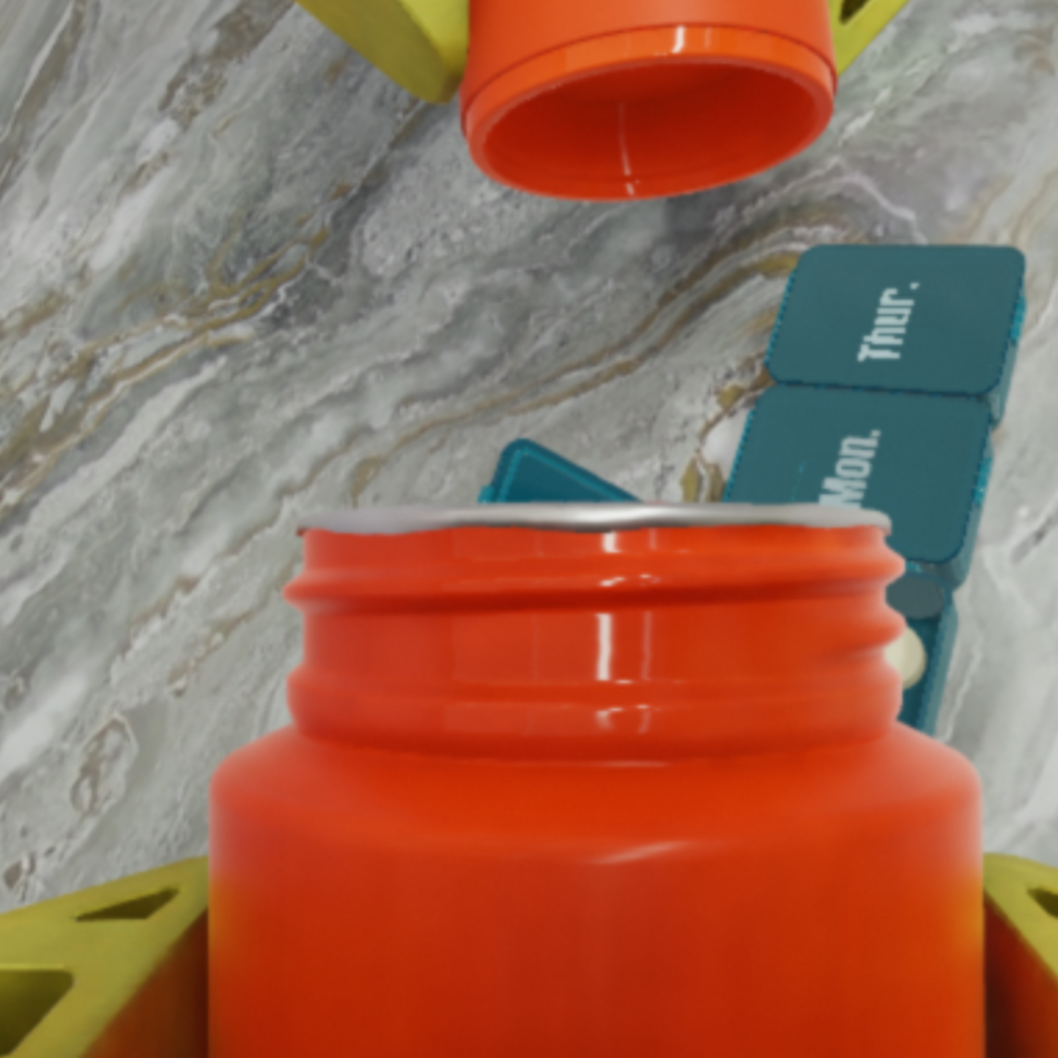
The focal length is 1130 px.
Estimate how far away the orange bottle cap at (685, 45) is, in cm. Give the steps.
Actual size ~ 4.6 cm
Edge pixels: (464, 73), (829, 27)
Size in pixels = sqrt((829 - 464)**2 + (73 - 27)**2) = 368 px
Distance = focal length * actual size / size in pixels = 1130 * 4.6 / 368 = 14.1 cm
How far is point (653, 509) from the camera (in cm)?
6.1
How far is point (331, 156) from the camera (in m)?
0.31
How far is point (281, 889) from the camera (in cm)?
6.1
